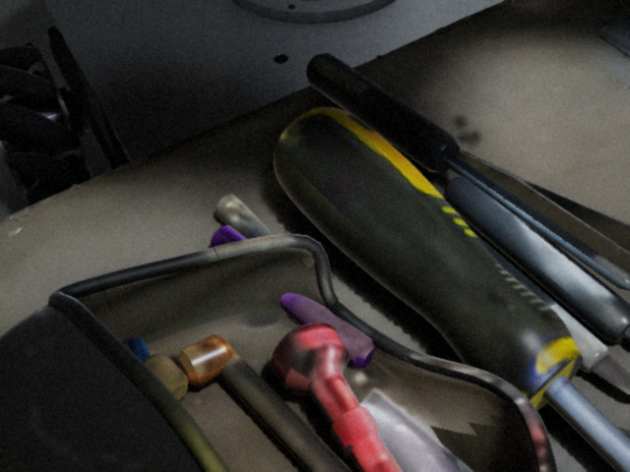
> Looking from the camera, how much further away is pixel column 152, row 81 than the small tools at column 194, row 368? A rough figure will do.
0.47 meters
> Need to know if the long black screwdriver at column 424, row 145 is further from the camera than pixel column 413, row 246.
Yes
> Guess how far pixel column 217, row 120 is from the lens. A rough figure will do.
0.67 meters
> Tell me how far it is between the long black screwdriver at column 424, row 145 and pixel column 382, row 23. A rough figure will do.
0.48 meters
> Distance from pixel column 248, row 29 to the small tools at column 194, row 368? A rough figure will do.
0.56 meters
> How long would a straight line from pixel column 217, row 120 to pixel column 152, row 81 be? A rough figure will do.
0.08 meters
